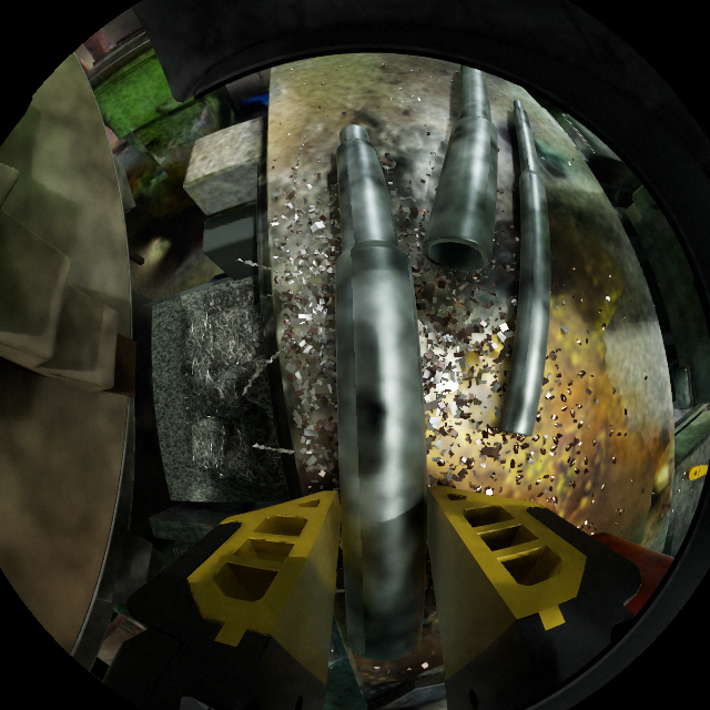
Depth of the stepped metal cylinder at (375, 598) from the viewer (centimeters)? Leave out the unit. 6.4
For the point at (257, 341) and the point at (120, 206), how much farther from the camera is the first (centimeters)? Leave out the unit. 16.7
What's the z-distance of the point at (53, 320) from the camera (centimeters)? Leave out the unit. 3.9
What distance separates the point at (569, 466) from the camera (centimeters)? Leave out the unit. 9.2
What depth does the camera see the point at (535, 494) at (centimeters)? Leave out the unit. 9.1
I'd like the distance from the camera to the point at (359, 591). Answer in centimeters. Leave out the unit. 6.6
Report the depth value at the point at (429, 121). Answer in centimeters. Leave out the unit. 12.6
